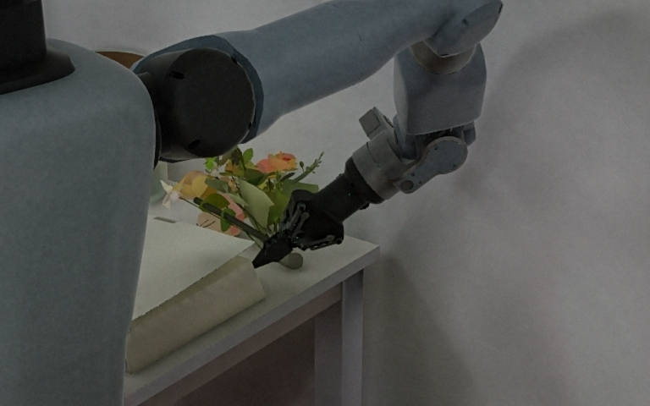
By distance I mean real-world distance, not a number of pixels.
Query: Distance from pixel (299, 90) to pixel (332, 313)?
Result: 0.81 m
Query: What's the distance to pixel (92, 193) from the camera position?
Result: 1.44 m
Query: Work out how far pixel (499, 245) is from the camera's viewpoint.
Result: 2.30 m
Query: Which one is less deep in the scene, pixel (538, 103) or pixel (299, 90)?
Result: Pixel (299, 90)
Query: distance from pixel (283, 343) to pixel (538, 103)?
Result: 0.63 m
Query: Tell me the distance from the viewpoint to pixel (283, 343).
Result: 2.60 m
